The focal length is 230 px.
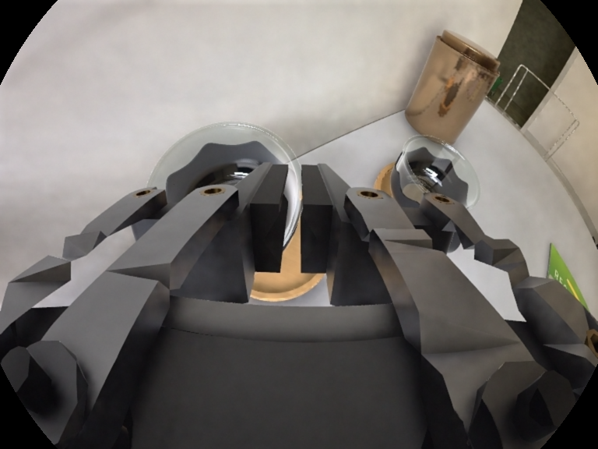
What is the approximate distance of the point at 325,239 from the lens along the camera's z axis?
61 millimetres

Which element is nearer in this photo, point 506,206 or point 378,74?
point 378,74

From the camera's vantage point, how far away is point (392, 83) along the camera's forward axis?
0.717 feet

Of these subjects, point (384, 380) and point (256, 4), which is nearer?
point (384, 380)

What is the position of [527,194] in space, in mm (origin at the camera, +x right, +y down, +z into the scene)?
(371, -49, 233)

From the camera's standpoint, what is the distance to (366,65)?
0.565ft

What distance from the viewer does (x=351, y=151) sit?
234 mm

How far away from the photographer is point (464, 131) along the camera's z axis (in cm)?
27.9

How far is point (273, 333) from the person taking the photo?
0.022 m

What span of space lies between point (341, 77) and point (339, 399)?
0.707ft

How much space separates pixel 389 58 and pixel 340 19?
92 mm

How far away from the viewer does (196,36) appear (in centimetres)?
8.1

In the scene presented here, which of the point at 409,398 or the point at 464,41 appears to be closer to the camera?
the point at 409,398

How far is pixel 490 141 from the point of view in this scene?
279 mm

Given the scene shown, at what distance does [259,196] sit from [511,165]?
0.435 m

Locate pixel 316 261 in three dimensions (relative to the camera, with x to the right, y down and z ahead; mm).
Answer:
(5, 11, 64)

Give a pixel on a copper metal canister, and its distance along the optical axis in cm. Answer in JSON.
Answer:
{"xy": [459, 96], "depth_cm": 18.4}

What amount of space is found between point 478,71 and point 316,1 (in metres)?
0.185
